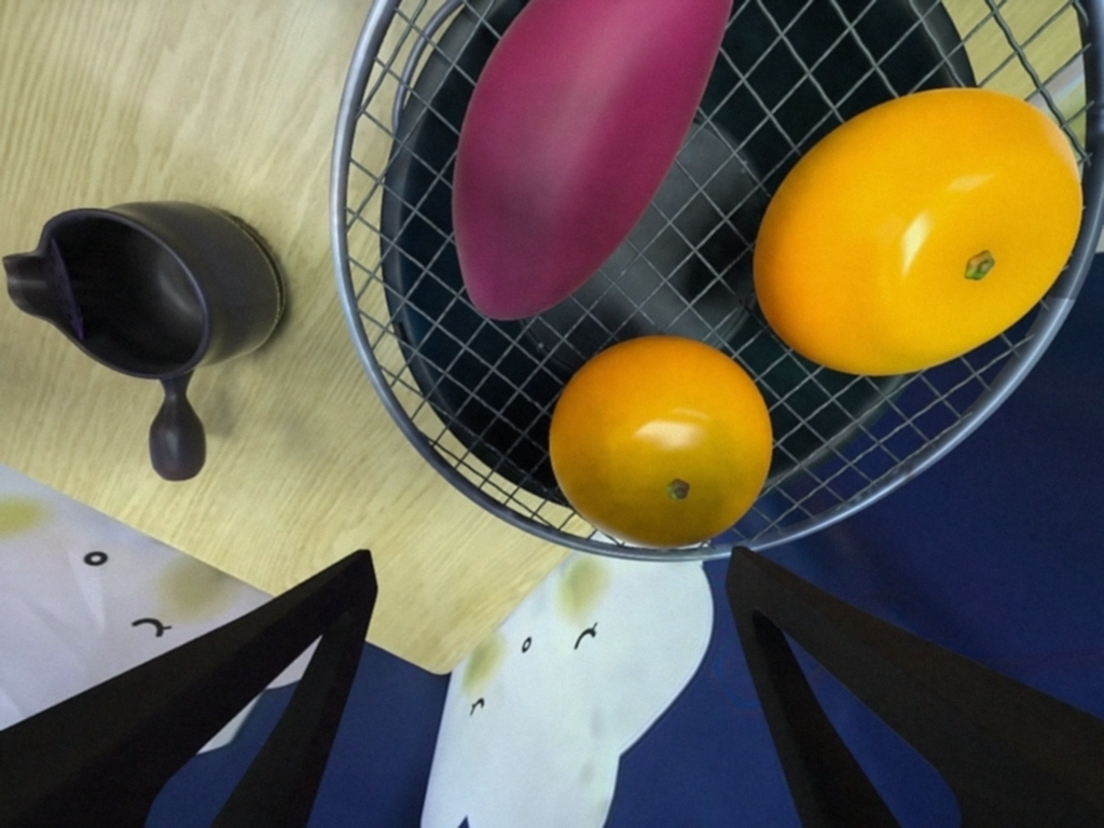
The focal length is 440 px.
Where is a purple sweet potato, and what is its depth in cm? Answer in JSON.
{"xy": [583, 76], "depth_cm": 9.8}
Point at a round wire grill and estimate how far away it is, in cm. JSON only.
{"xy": [1030, 353], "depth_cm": 16.8}
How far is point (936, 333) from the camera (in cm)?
11.3
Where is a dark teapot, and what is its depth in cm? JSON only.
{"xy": [215, 277], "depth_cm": 26.6}
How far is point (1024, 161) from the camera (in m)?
0.096
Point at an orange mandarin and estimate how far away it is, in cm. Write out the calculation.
Position in the image: (660, 415)
Edge pixels: (549, 442), (771, 442)
Apparent size = 771 − 549 = 222 px
Physical size ≈ 7.0 cm
Depth = focal length × physical size / apparent size = 440 × 7.0 / 222 = 13.9 cm
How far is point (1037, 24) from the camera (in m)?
0.270
